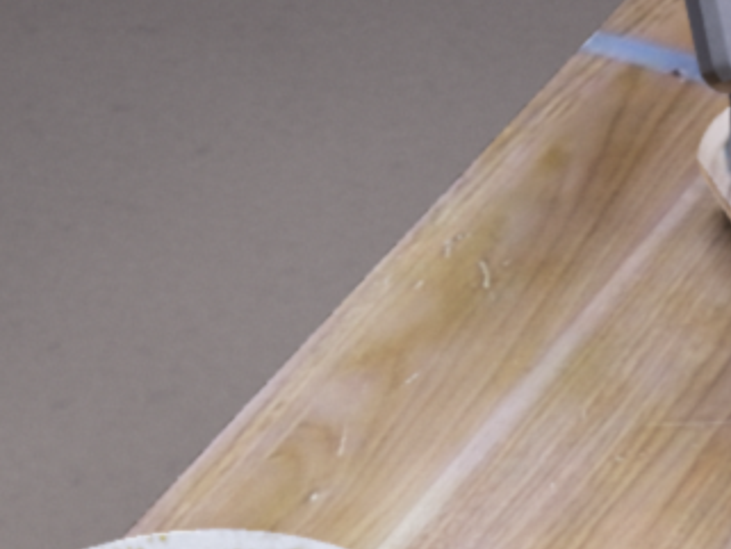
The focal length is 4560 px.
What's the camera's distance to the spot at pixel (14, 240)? Roughly 3.69 m.
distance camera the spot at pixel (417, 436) Roughly 2.06 m.
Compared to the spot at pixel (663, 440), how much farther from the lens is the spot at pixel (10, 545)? Roughly 1.34 m.
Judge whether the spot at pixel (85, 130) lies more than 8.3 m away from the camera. No.
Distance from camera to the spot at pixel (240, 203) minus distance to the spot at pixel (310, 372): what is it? Roughly 1.60 m.
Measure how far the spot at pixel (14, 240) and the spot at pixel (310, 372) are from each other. Roughly 1.61 m.
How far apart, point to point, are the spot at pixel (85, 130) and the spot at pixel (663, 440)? Roughly 1.81 m.
